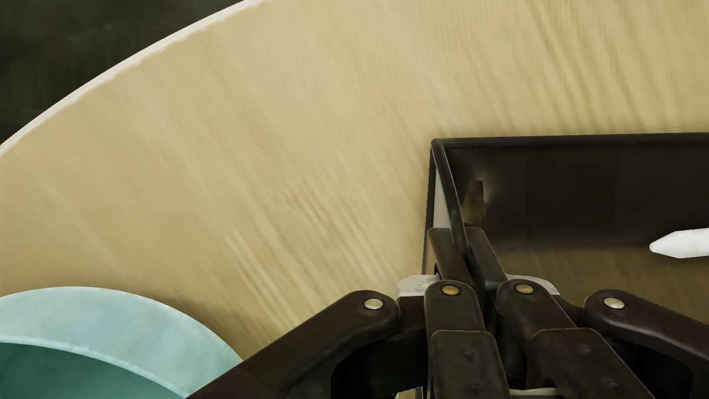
Query: State whether the white pen at column 684, row 243 appears left or right of the gripper. Reply in plain English.
Result: The white pen at column 684, row 243? right.
Query: Need depth of the white pen at column 684, row 243 from the camera. Round it. Reply in plain English.
Result: Close to 0.20m.
